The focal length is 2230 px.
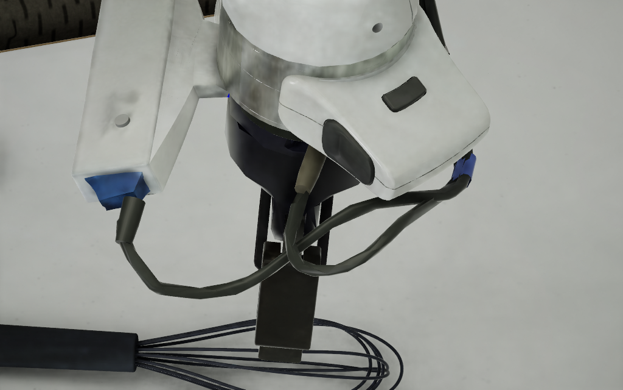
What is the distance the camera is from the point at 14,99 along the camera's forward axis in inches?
52.99

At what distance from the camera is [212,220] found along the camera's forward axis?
1.299 m

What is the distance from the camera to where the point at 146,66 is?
1.011 metres

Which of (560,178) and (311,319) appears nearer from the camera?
(311,319)

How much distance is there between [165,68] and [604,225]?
15.78 inches

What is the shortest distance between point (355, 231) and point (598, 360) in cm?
16.0

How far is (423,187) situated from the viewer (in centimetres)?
132.9

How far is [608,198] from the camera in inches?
52.59

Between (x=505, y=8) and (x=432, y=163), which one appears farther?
(x=505, y=8)

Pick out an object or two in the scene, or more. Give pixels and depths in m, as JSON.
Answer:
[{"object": "black whisk", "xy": [89, 345], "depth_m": 1.197}]

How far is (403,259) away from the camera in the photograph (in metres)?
1.292

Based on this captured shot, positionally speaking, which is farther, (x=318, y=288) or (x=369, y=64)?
(x=318, y=288)

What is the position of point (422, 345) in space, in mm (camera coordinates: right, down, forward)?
(62, 84, 1254)

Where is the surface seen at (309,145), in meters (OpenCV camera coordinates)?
(-0.001, -0.022, 1.009)

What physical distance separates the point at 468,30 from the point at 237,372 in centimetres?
30.8

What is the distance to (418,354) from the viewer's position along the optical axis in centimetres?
125.0

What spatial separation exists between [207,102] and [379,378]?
253mm

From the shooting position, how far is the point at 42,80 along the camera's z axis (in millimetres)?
1358
